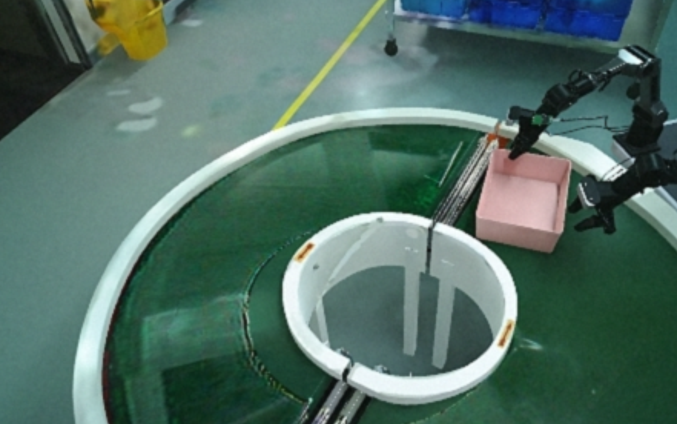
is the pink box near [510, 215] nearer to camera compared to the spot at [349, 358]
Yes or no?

No.

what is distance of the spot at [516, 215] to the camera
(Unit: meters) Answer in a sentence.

The camera's distance to the spot at [516, 215] comes out to 1.7m.

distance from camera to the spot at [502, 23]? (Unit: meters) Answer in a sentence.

The camera is separated from the spot at [502, 23] by 3.3m.

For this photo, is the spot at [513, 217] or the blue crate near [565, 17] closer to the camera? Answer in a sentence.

Of the spot at [513, 217] and the blue crate near [565, 17], the camera is closer to the spot at [513, 217].

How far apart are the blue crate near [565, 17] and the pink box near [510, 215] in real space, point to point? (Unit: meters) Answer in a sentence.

The blue crate near [565, 17] and the pink box near [510, 215] are 1.9m apart.

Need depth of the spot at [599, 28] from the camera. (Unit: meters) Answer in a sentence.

In camera coordinates, the spot at [599, 28] has a depth of 3.1m.

